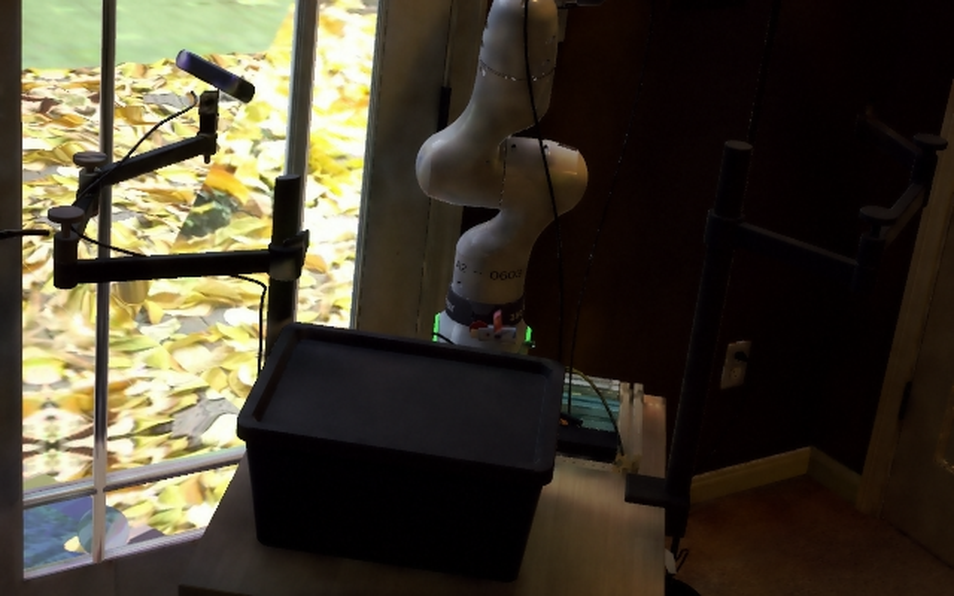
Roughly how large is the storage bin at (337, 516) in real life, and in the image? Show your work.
True size ~ 36.2 cm
Edges: (251, 494), (528, 535)
Apparent size = sqrt((528 - 251)**2 + (535 - 494)**2) = 280 px
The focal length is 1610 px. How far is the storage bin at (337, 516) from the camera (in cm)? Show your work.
Depth = focal length * true size / apparent size = 1610 * 36.2 / 280 = 208.2 cm
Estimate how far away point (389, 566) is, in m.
2.118
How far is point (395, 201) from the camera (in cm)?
296.8
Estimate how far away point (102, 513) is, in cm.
288.3
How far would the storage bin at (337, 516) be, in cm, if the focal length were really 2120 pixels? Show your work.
Depth = focal length * true size / apparent size = 2120 * 36.2 / 280 = 274.1 cm
